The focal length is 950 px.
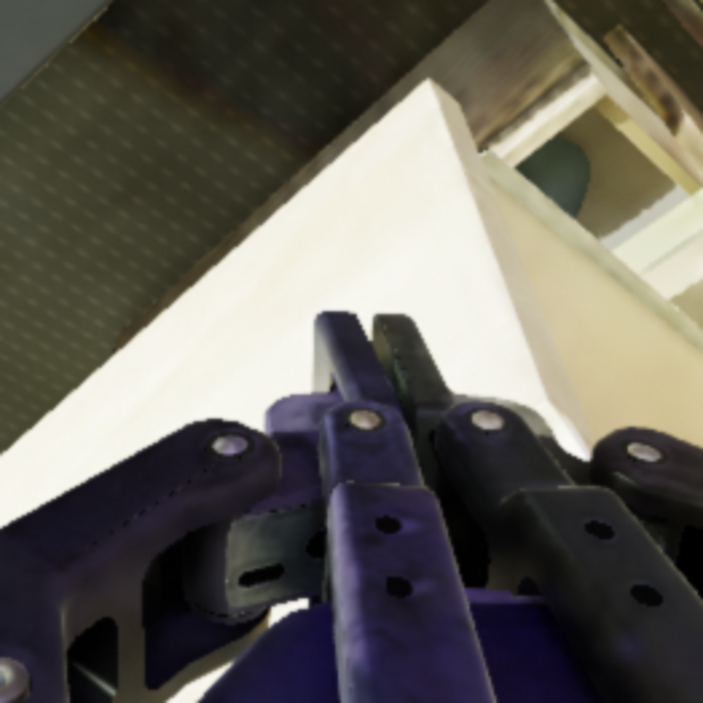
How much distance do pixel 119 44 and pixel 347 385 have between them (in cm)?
82.8

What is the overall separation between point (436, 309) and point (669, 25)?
786 millimetres

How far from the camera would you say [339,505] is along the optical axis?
0.101 metres

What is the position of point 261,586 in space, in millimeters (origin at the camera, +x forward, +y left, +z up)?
(122, 12, -28)

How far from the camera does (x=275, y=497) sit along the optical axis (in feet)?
0.391

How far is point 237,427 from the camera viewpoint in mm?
123

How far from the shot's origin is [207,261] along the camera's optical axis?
1025 mm

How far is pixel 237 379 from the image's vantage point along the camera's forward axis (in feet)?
1.129

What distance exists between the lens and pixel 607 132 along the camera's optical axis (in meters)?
0.949

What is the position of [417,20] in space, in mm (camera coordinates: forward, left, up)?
(904, -63, 324)

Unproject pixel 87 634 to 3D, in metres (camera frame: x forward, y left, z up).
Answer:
(0.106, 0.029, -0.030)

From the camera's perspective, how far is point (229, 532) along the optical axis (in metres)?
0.116

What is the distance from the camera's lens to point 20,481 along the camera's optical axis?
1.446 ft

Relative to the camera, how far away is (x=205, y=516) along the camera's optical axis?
4.39 inches
